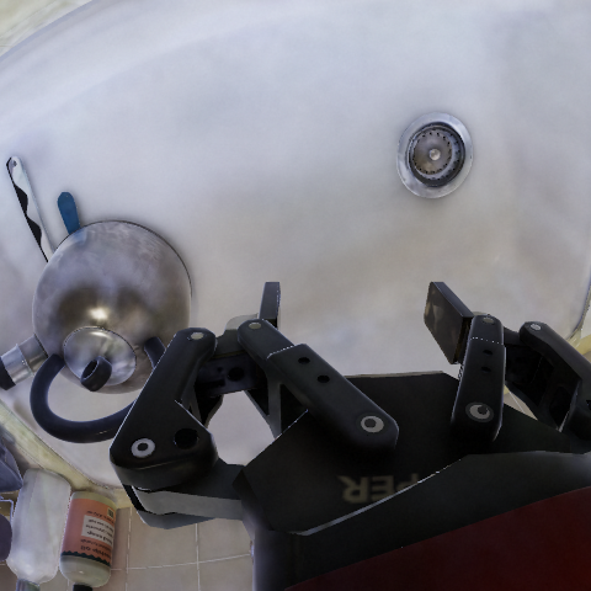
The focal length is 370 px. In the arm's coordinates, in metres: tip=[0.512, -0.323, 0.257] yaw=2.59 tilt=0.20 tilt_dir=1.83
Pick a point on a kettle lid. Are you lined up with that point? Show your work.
Kettle lid: at (106, 347)
Where the gripper would land: (280, 163)
Gap right in the image ≈ -0.186 m
Gap up in the image ≈ -0.121 m
Image right, in the arm's axes = (cos(yaw), sin(yaw)) = (cos(2.59), sin(2.59)) = (-0.852, 0.524)
Image up, in the arm's axes = (-sin(yaw), cos(yaw)) = (-0.524, -0.852)
Move = gap right · image right + gap up · image up = -0.186 · (-0.852, 0.524) + (-0.121) · (-0.524, -0.852) = (0.222, 0.006) m
New position = tip + move = (0.512, -0.323) + (0.222, 0.006) = (0.734, -0.317) m
Distance to move = √(0.222² + 0.006²) = 0.222 m
Lined up (within 0.02 m)? 0.222 ≥ 0.02, so no
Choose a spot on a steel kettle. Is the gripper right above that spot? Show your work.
Steel kettle: at (126, 292)
Where the gripper would land: (280, 163)
Gap right in the image ≈ -0.162 m
Gap up in the image ≈ -0.081 m
Image right, in the arm's axes = (cos(yaw), sin(yaw)) = (cos(2.59), sin(2.59)) = (-0.852, 0.524)
Image up, in the arm's axes = (-sin(yaw), cos(yaw)) = (-0.524, -0.852)
Move = gap right · image right + gap up · image up = -0.162 · (-0.852, 0.524) + (-0.081) · (-0.524, -0.852) = (0.180, -0.016) m
New position = tip + move = (0.512, -0.323) + (0.180, -0.016) = (0.692, -0.339) m
Distance to move = √(0.180² + (-0.016)²) = 0.181 m
Lined up (within 0.02 m)? 0.181 ≥ 0.02, so no
